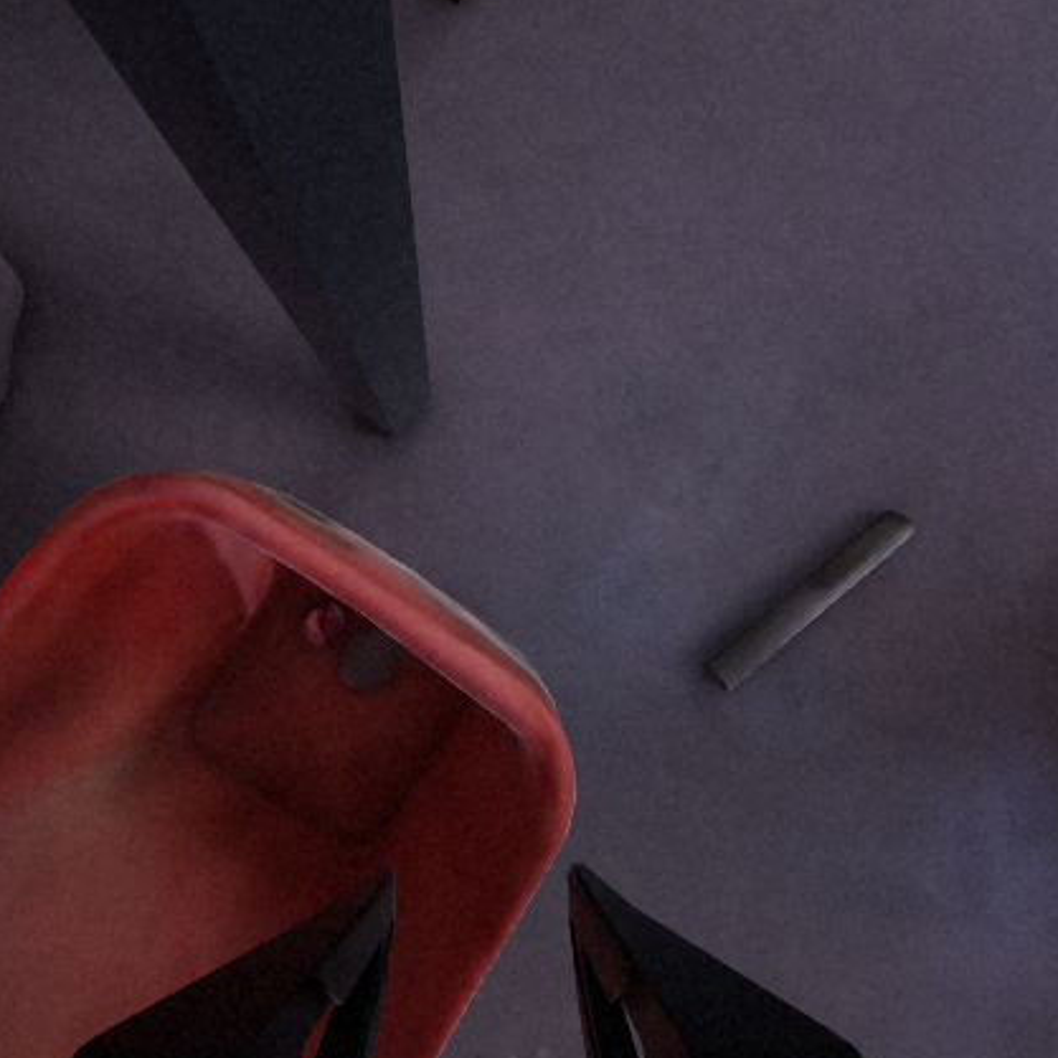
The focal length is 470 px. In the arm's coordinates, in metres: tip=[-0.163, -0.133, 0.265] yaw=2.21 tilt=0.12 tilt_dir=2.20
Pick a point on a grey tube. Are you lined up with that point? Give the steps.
Grey tube: pixel (800, 594)
Going straight down, the gripper lands at: (460, 677)
Gap right in the image: about 0.262 m
Gap up in the image: about 0.054 m
Image right, in the arm's axes = (cos(yaw), sin(yaw)) = (cos(2.21), sin(2.21)) = (-0.597, 0.803)
Image up, in the arm's axes = (-sin(yaw), cos(yaw)) = (-0.803, -0.597)
Move = gap right * image right + gap up * image up = 0.262 * (-0.597, 0.803) + 0.054 * (-0.803, -0.597) = (-0.200, 0.178) m
New position = tip + move = (-0.163, -0.133) + (-0.200, 0.178) = (-0.363, 0.045) m
Length of the move = sqrt((-0.200)^2 + 0.178^2) = 0.268 m
Lined up (within 0.02 m)? 0.268 >= 0.02, so no
